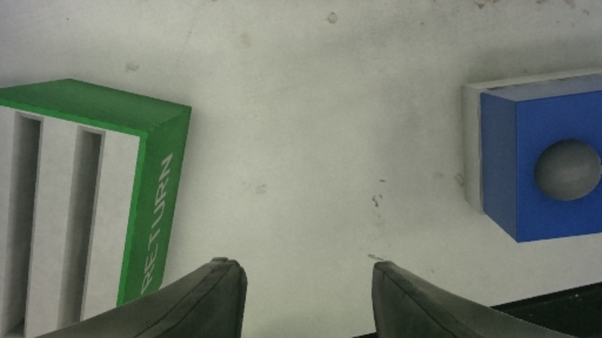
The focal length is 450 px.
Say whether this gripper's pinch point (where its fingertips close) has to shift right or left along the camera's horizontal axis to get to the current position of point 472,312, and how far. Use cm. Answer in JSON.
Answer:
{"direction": "right", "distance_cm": 2.7}

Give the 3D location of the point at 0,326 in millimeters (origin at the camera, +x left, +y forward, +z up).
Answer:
(166, 248, -88)

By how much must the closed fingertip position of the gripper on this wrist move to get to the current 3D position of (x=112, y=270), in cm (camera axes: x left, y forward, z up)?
(10.2, 11.5, -3.0)

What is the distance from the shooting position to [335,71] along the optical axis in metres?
0.301

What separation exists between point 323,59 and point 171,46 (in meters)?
0.102

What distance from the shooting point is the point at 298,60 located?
11.79 inches

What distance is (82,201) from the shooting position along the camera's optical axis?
0.780ft

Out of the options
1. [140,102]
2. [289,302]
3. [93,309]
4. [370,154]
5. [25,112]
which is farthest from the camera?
[289,302]

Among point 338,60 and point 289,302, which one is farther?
point 289,302

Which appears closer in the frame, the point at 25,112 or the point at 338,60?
the point at 25,112

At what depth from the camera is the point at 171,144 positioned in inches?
10.69

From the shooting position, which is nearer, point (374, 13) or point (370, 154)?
point (374, 13)

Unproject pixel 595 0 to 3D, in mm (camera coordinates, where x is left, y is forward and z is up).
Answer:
(-190, 289, 109)

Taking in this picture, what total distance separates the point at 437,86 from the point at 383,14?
60 mm

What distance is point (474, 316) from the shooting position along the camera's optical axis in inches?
2.85

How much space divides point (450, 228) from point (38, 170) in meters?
0.269

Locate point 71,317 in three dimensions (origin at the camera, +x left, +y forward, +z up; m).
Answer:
(0.133, 0.258, -0.086)

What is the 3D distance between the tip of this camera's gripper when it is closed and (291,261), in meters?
0.220

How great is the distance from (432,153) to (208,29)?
6.87 inches

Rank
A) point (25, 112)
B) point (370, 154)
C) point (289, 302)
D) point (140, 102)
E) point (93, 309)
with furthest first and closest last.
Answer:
point (289, 302) > point (370, 154) > point (140, 102) > point (93, 309) > point (25, 112)

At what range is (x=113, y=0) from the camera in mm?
290

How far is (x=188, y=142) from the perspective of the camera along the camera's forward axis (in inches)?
12.39

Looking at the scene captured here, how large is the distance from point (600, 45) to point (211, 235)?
11.75 inches

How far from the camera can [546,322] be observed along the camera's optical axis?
35.4 cm

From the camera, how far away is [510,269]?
34.1cm

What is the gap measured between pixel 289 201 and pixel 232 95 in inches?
3.38

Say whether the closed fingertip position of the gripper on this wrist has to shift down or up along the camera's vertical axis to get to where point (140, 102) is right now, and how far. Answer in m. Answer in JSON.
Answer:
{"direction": "up", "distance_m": 0.066}
